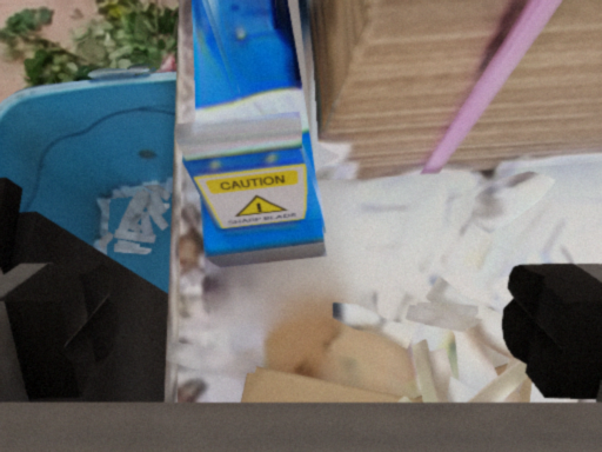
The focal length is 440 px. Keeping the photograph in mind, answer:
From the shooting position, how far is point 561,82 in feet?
0.606

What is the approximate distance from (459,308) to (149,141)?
84.9cm

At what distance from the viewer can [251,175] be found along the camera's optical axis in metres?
0.165

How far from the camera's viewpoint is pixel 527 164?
25.7 cm

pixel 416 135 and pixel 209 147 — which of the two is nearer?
pixel 209 147

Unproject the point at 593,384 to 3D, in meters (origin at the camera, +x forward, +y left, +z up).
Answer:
(0.071, -0.047, -0.025)

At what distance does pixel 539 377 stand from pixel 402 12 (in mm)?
124

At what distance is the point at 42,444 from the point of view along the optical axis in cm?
2.9

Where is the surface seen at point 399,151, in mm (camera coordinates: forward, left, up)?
(231, -51, 39)

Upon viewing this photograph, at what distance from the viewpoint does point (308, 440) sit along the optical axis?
2.9 centimetres

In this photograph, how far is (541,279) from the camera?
0.075 metres

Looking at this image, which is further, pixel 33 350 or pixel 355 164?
pixel 355 164

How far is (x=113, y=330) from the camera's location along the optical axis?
0.085 meters

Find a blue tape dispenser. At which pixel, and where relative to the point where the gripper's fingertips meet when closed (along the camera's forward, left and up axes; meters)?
[248, 225], offset (0.127, 0.027, 0.014)

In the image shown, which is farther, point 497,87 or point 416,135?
point 416,135

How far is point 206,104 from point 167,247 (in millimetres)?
862

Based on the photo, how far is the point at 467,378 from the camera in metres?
0.211

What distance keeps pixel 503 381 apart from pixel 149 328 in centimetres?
34.0
